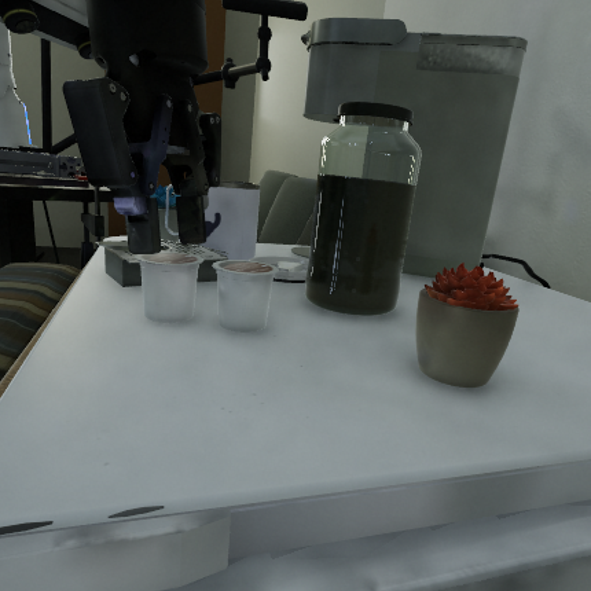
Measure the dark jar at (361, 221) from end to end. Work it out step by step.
True span: about 16.7 cm
Edges: (350, 314), (375, 116)
Apparent span = sqrt((375 - 350)^2 + (314 - 116)^2) = 200 px
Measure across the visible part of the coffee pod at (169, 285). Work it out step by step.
True span: about 5.6 cm
Edges: (169, 251), (169, 322)
Apparent span = 322 - 251 = 71 px
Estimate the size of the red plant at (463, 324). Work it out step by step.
True span: about 7.6 cm
Edges: (448, 384), (478, 266)
Apparent span = sqrt((478 - 448)^2 + (384 - 266)^2) = 122 px
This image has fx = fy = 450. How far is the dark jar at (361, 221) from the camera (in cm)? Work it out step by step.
Depth = focal length * true span / apparent span = 450 * 16.7 / 200 = 37.6 cm
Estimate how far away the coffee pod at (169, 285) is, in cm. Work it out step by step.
Depth = focal length * true span / apparent span = 450 * 5.6 / 71 = 35.5 cm
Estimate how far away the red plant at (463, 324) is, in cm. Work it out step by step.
Depth = focal length * true span / apparent span = 450 * 7.6 / 122 = 28.0 cm
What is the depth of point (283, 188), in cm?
193.1
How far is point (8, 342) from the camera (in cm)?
41.7
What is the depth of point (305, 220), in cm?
158.1
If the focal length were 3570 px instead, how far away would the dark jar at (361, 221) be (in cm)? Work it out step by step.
Depth = focal length * true span / apparent span = 3570 * 16.7 / 200 = 298.1 cm
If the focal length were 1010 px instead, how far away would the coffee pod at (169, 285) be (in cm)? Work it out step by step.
Depth = focal length * true span / apparent span = 1010 * 5.6 / 71 = 79.7 cm
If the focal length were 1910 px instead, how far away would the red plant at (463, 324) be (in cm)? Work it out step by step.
Depth = focal length * true span / apparent span = 1910 * 7.6 / 122 = 119.0 cm
